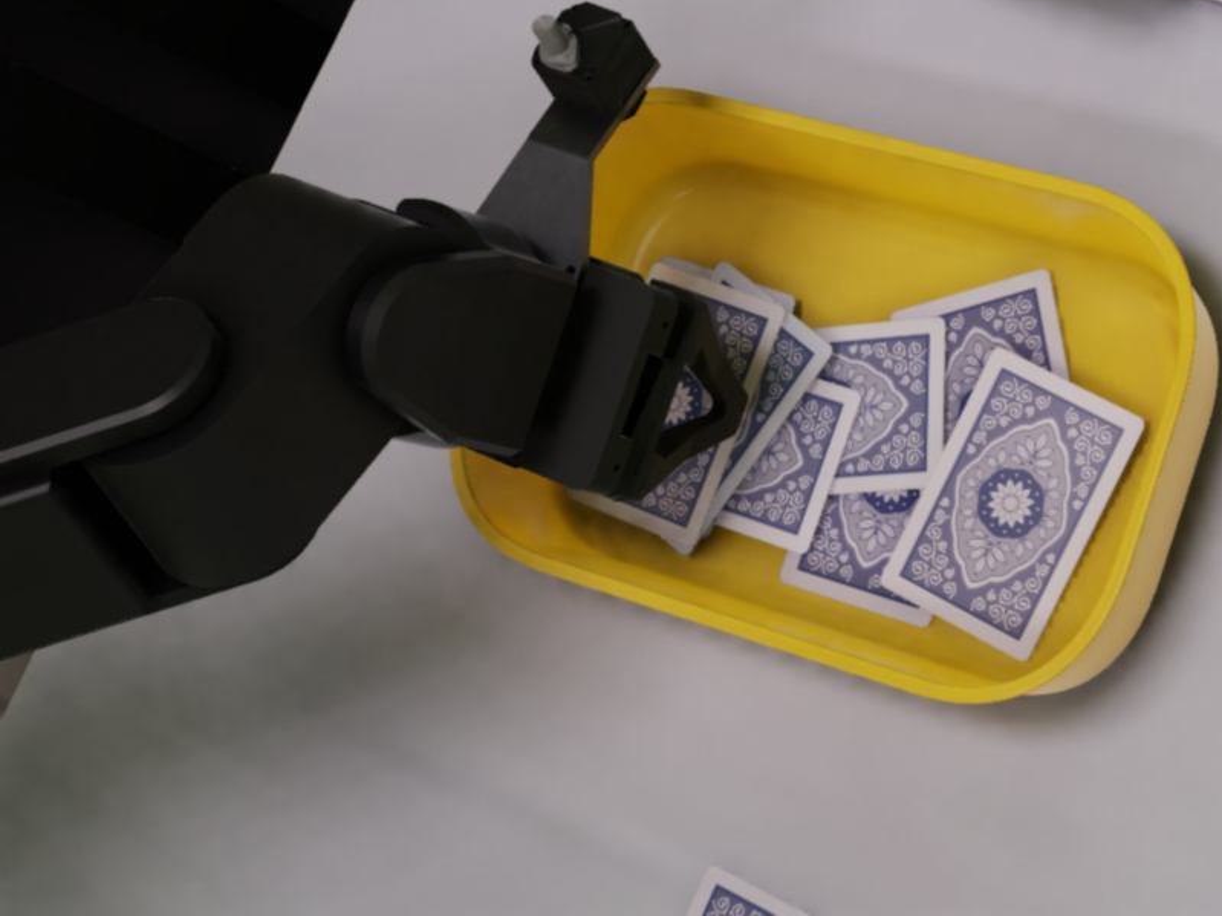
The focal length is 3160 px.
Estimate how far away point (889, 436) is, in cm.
104.0
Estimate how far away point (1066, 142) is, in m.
1.04
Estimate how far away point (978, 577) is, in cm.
101.7
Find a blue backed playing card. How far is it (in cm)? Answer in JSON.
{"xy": [903, 445], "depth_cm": 103.7}
